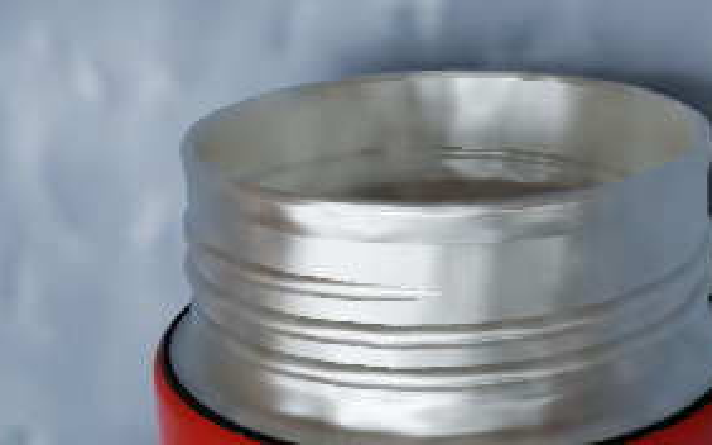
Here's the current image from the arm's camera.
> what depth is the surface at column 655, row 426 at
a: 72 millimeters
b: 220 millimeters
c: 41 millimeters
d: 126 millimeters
d
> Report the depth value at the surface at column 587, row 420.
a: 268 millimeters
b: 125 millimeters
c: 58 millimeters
b
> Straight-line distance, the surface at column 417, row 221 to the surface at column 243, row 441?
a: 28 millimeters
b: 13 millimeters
a
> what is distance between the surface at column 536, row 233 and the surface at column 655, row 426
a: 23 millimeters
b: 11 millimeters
a
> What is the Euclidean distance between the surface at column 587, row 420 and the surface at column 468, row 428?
11 millimeters
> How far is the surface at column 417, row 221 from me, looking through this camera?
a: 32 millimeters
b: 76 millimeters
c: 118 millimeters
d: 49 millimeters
c
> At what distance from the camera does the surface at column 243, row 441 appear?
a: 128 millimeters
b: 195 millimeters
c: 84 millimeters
a
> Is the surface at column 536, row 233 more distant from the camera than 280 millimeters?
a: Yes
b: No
b
